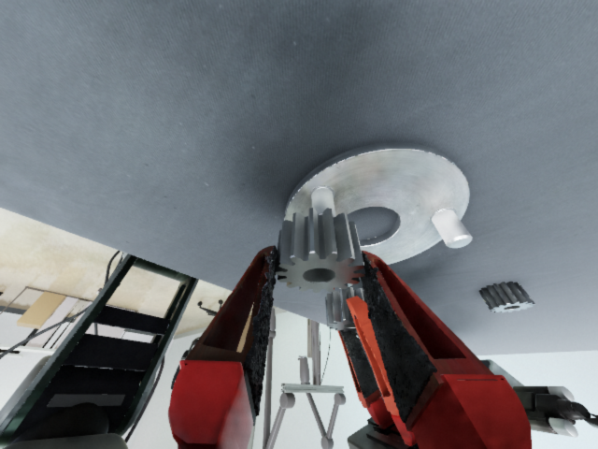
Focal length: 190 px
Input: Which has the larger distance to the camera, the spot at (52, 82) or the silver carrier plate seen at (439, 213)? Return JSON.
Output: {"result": "silver carrier plate seen at (439, 213)"}
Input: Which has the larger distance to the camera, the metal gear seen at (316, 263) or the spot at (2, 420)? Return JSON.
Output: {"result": "spot at (2, 420)"}
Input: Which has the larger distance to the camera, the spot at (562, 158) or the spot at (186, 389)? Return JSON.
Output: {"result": "spot at (562, 158)"}
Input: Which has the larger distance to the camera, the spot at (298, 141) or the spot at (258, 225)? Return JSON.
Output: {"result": "spot at (258, 225)"}
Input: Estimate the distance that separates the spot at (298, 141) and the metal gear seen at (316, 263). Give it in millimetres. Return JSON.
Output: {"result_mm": 72}
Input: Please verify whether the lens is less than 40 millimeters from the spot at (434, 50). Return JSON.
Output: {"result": false}
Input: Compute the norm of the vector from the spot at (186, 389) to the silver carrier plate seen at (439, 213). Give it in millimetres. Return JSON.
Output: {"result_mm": 162}
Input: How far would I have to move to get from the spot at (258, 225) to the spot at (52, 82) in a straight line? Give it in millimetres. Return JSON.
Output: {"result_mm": 133}
